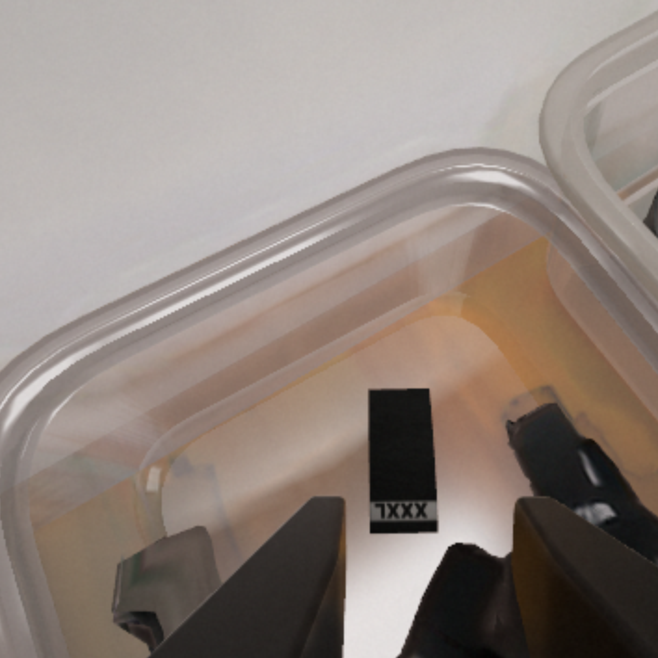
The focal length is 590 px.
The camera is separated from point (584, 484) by 4.8 in.
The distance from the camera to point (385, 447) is 4.6 in.
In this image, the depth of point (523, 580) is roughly 2.7 in.
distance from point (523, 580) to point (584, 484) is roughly 2.5 in
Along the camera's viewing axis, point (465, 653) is 4.6 in out.
